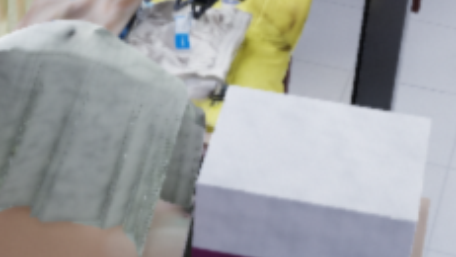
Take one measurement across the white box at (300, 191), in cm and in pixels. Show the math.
Real size ≈ 45.9 cm
Edges: (199, 175), (418, 211)
Size in pixels = √((418 - 199)² + (211 - 175)²) = 222 px
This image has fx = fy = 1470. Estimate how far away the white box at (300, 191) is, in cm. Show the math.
Depth = focal length · real size / size in pixels = 1470 · 45.9 / 222 = 303.9 cm
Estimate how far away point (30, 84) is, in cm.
331.7
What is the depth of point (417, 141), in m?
3.220
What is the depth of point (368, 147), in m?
3.190
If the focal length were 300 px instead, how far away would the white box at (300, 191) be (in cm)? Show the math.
Depth = focal length · real size / size in pixels = 300 · 45.9 / 222 = 62.0 cm
